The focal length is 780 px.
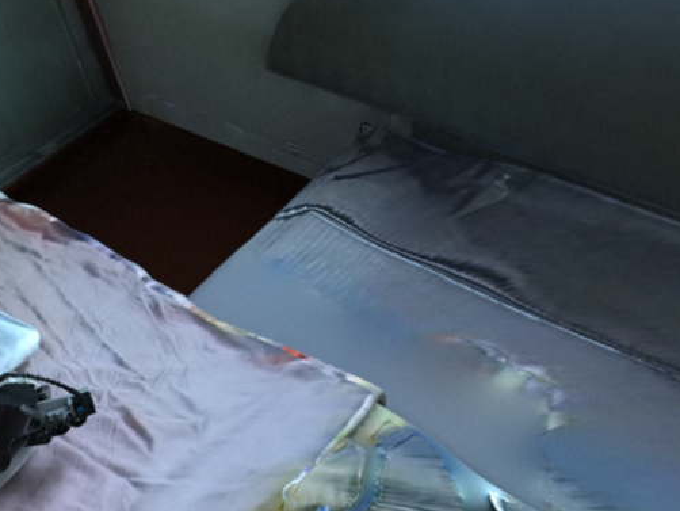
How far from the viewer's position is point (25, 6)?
2.340 metres

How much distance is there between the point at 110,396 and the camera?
136.3 cm

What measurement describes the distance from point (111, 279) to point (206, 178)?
2.887ft

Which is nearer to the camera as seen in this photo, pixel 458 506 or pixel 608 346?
pixel 458 506

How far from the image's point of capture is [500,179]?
65.86 inches

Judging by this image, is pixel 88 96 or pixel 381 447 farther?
pixel 88 96

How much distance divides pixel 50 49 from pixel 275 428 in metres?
1.717

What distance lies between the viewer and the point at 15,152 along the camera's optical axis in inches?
98.47

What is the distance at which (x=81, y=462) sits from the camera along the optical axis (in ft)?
4.204

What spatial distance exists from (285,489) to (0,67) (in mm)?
1753

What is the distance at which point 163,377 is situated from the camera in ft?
4.521

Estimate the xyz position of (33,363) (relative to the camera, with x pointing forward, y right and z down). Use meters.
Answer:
(1.442, -0.563, 0.199)

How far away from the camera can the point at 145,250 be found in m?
2.206

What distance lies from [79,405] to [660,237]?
3.687 ft

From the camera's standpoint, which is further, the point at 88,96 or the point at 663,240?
the point at 88,96

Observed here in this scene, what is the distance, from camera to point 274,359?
4.527 ft

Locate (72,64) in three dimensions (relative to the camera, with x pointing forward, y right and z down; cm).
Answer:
(255.0, -87.5, -62.5)
